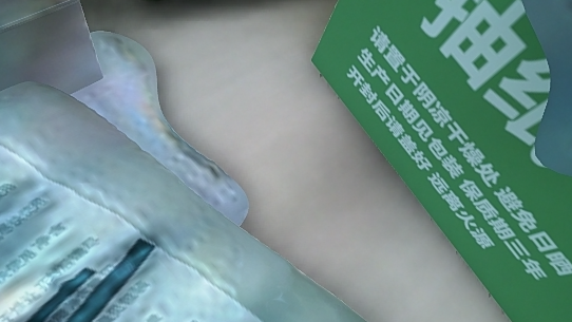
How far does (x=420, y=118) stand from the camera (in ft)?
0.483

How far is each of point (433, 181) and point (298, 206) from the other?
0.052 m

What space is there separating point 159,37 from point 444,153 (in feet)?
0.397

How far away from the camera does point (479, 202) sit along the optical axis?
143 millimetres

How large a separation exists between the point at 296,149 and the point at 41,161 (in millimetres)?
89

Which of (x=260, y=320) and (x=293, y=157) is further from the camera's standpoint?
(x=293, y=157)

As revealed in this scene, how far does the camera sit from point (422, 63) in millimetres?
135

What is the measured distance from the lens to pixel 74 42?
0.127 metres

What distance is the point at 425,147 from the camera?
152 millimetres

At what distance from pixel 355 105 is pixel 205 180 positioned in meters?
0.073

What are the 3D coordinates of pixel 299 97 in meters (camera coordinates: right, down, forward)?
(0.006, -0.027, 0.178)

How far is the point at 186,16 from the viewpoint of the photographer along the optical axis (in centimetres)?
18.1

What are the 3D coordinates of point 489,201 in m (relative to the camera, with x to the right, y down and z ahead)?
(0.069, 0.014, 0.139)

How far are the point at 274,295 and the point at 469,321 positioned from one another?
0.299 ft

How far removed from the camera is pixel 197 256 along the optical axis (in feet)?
0.356

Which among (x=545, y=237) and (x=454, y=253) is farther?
(x=454, y=253)

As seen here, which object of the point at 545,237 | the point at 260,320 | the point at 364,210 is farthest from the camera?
the point at 364,210

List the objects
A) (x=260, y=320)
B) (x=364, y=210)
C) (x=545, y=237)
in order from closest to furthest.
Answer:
(x=260, y=320)
(x=545, y=237)
(x=364, y=210)

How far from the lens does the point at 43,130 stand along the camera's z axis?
0.386ft

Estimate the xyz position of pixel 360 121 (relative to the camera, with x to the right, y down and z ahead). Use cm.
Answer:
(3.2, -1.6, 17.7)

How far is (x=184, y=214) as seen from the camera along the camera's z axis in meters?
0.114

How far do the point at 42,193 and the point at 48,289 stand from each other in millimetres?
25

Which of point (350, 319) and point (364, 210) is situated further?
point (364, 210)
